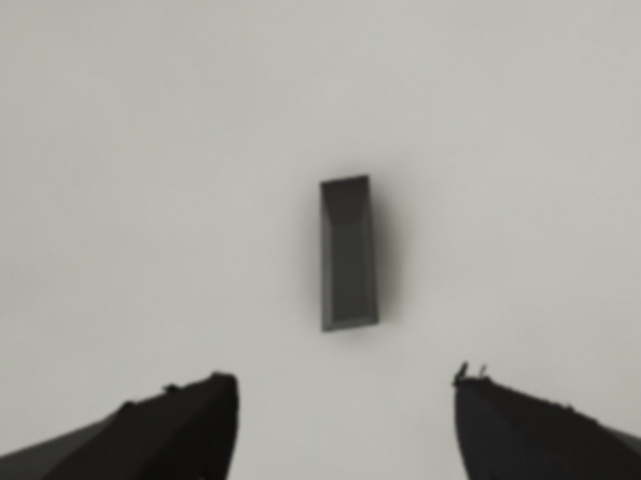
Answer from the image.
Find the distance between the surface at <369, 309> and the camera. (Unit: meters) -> 0.240 m
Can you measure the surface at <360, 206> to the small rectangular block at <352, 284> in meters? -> 0.020 m
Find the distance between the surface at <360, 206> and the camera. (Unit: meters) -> 0.236 m
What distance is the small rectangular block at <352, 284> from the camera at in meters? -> 0.236 m
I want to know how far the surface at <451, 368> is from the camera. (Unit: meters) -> 0.260 m
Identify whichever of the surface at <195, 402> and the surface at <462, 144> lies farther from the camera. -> The surface at <462, 144>
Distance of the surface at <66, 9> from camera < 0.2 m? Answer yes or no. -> No
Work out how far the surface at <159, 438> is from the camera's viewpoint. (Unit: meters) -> 0.118 m
